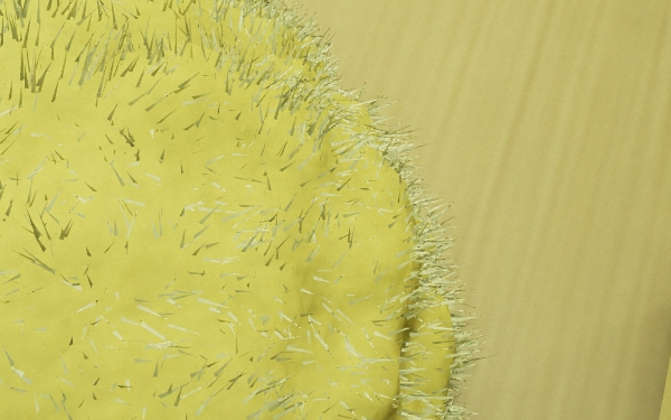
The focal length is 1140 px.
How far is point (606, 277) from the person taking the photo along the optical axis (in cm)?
23.8

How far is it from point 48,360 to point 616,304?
0.460 ft

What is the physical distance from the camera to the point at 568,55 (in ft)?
0.901

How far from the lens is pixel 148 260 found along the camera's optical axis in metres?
0.134

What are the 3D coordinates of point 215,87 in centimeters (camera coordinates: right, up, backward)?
(-1.6, 1.6, -15.0)

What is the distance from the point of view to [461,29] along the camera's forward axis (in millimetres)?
282

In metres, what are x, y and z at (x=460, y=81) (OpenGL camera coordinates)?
(0.030, 0.031, -0.272)

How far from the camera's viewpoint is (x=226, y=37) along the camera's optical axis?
0.548ft

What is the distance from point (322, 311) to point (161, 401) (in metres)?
0.028

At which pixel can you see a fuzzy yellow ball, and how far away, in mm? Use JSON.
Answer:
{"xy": [179, 131], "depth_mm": 144}

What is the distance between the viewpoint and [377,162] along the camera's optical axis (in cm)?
16.9

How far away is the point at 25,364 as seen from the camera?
0.125 meters

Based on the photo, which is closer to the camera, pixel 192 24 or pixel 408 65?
pixel 192 24

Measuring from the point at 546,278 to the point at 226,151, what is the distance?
0.111 metres

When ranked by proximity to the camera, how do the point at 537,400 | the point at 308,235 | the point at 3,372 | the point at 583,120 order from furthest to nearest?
the point at 583,120, the point at 537,400, the point at 308,235, the point at 3,372

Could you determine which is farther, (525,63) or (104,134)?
(525,63)

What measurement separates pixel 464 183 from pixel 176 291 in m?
0.130

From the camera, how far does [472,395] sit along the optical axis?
22.4 cm
